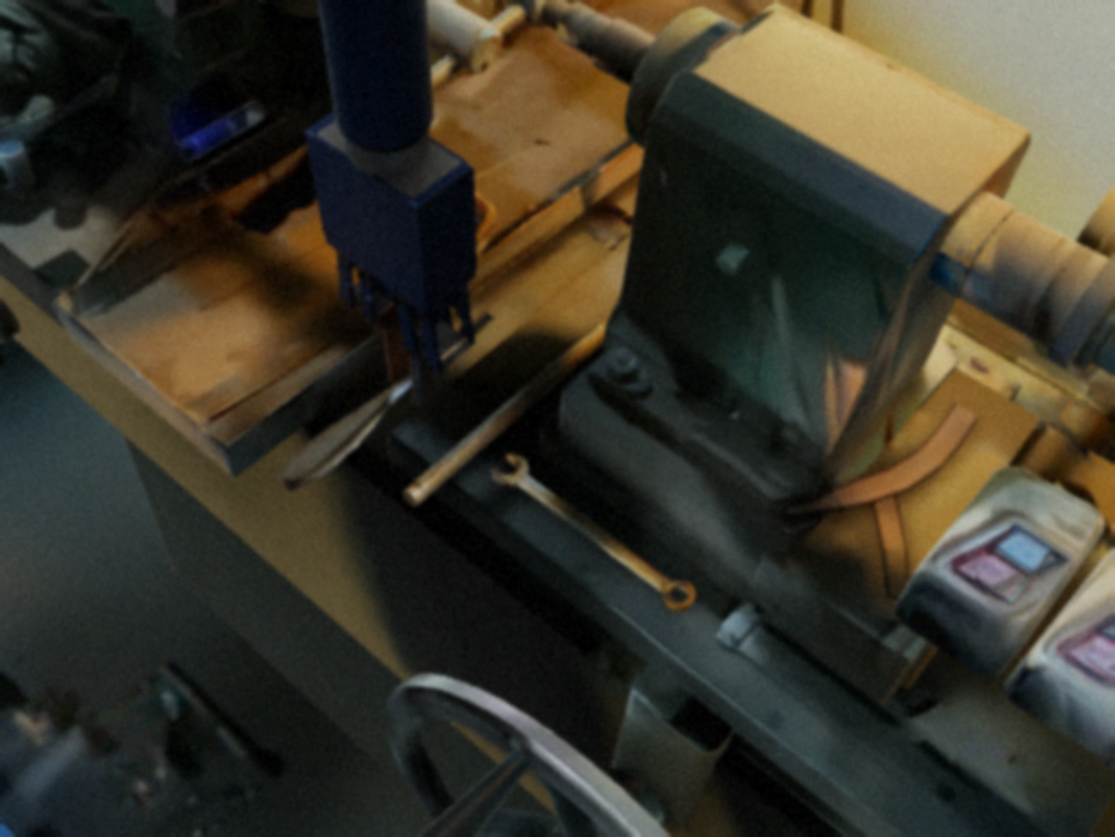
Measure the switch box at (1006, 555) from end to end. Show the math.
Physical size: about 10.1 cm
Endpoints: (940, 649), (1055, 486)
Apparent size = sqrt((1055 - 940)^2 + (649 - 486)^2) = 199 px
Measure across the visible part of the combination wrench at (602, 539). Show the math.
Physical size: about 14.3 cm
Endpoints: (513, 473), (689, 605)
Apparent size = sqrt((689 - 513)^2 + (605 - 473)^2) = 220 px
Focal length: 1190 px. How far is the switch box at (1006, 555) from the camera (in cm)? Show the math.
Depth = focal length * physical size / apparent size = 1190 * 10.1 / 199 = 60.4 cm
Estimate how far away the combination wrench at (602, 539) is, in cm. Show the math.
Depth = focal length * physical size / apparent size = 1190 * 14.3 / 220 = 77.3 cm
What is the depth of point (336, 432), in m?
0.729
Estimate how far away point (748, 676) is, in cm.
69.7
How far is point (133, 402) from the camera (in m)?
1.084
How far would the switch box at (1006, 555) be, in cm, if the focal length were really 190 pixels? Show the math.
Depth = focal length * physical size / apparent size = 190 * 10.1 / 199 = 9.6 cm
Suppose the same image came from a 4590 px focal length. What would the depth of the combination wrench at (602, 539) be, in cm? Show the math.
Depth = focal length * physical size / apparent size = 4590 * 14.3 / 220 = 298.4 cm
